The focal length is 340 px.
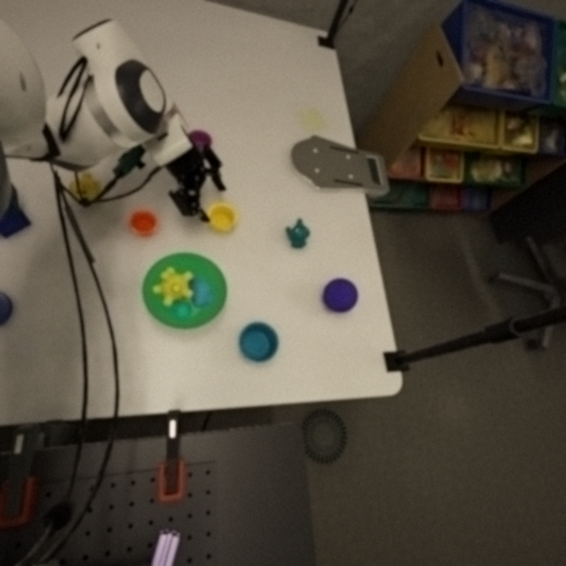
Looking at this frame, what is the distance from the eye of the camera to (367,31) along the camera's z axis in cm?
122.9

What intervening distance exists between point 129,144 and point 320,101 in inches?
29.79

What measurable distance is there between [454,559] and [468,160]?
1662mm

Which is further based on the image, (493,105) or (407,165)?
(407,165)

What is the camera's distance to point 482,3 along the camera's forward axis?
3.554 ft

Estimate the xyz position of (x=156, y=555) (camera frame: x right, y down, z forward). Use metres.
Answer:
(-0.159, 0.345, 0.428)

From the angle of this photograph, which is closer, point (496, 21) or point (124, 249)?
point (124, 249)

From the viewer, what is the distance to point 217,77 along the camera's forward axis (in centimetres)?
96.8

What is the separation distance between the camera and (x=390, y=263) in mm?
1717

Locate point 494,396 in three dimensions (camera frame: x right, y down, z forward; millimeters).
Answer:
(996, 534, 1591)

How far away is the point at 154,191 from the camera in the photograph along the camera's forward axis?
2.550 ft

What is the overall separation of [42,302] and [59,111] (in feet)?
1.164

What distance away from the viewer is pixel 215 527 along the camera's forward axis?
0.477 m

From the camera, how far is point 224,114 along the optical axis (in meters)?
0.922

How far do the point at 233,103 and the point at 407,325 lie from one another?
120.8 centimetres

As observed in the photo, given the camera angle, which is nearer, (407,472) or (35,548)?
(35,548)

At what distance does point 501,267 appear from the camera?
6.326 ft
